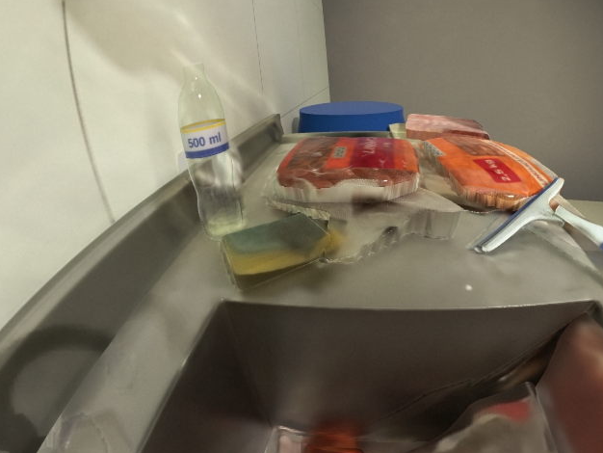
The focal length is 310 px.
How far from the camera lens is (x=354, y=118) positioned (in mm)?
892

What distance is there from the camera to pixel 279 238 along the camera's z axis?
36.3 cm

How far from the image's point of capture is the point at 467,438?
244 millimetres

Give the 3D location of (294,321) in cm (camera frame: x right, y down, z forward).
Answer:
(-0.8, 9.8, 30.9)

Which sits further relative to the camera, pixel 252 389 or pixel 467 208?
pixel 467 208

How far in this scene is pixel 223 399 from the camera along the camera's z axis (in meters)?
0.30

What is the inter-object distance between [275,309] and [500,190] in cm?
38.3

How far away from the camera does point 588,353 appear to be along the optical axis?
197mm

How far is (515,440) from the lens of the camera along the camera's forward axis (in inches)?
7.83

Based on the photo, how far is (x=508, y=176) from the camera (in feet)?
1.41

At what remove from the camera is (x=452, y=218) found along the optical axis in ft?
1.12

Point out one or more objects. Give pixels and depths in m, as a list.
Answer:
- clear plastic bottle [219,205]: 0.385 m
- red packaged meat [351,173]: 0.419 m

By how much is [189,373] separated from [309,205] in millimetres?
280

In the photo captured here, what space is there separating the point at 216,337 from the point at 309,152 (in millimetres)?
340

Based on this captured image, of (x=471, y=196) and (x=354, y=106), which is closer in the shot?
(x=471, y=196)

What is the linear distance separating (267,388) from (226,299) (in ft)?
0.58

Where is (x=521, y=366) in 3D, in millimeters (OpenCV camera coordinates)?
(280, 179, 293)
